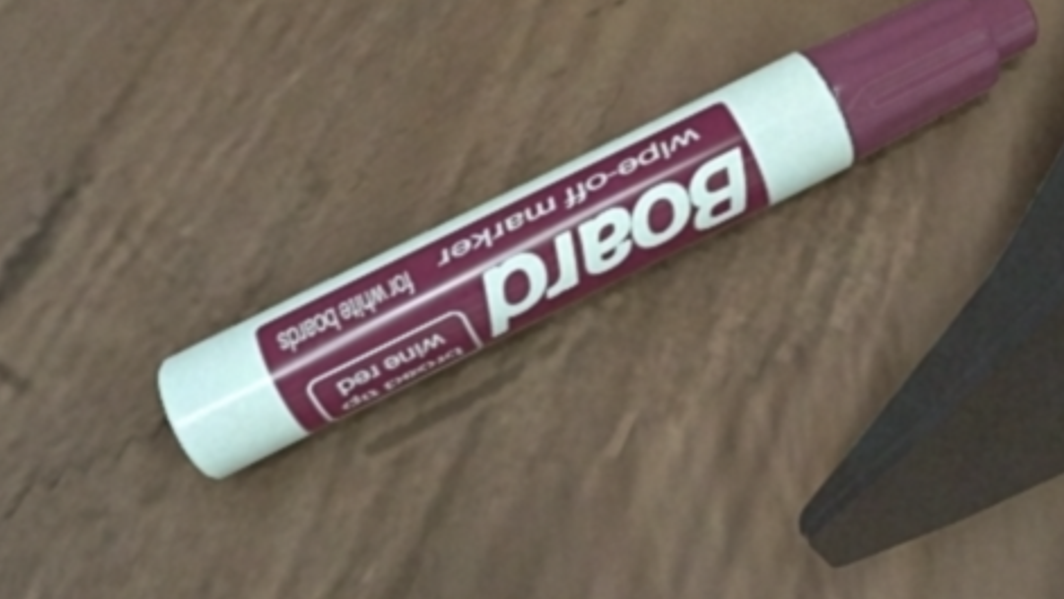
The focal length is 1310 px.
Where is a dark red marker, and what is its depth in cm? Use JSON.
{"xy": [635, 177], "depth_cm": 16.8}
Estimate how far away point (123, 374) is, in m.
0.182
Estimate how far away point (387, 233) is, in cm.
18.9
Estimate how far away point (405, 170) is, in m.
0.195
